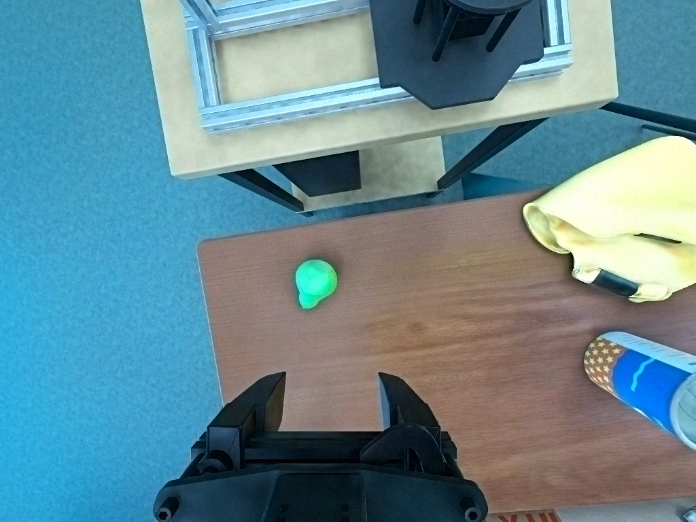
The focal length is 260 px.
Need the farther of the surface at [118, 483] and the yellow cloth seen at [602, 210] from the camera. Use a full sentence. Of the pair the surface at [118, 483] and the yellow cloth seen at [602, 210], the one farther out is the surface at [118, 483].
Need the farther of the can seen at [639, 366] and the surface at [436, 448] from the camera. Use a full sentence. Of the pair the can seen at [639, 366] and the surface at [436, 448], the one farther out is the can seen at [639, 366].
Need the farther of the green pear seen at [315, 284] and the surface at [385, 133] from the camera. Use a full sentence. Of the pair the green pear seen at [315, 284] and the surface at [385, 133], the one farther out is the surface at [385, 133].
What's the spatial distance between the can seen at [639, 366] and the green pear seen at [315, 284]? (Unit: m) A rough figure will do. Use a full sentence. In the real scene, the can seen at [639, 366] and the green pear seen at [315, 284] are separated by 0.28 m, point to point.
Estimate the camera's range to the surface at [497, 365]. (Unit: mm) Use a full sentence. The surface at [497, 365] appears at a camera distance of 270 mm.
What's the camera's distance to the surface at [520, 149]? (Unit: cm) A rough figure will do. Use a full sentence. The camera sees the surface at [520, 149] at a depth of 90 cm.
